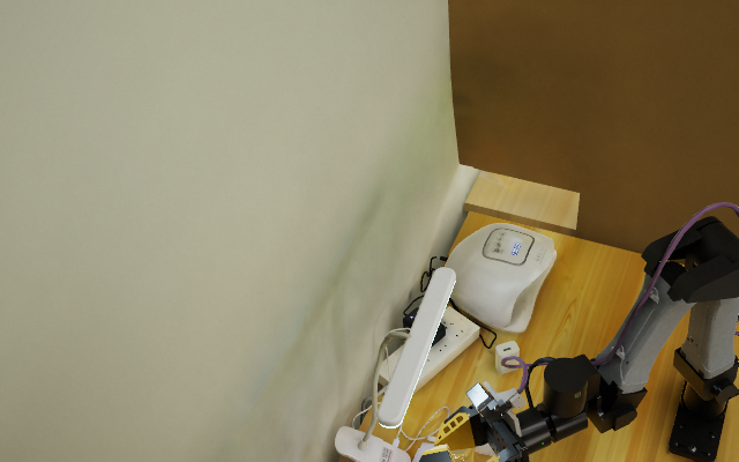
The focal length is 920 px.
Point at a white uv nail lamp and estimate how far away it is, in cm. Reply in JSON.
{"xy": [500, 300], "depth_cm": 158.6}
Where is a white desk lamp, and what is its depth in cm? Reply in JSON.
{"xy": [418, 335], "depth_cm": 118.6}
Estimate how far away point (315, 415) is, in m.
1.35
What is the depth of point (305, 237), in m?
1.17
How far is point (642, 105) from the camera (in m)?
1.50
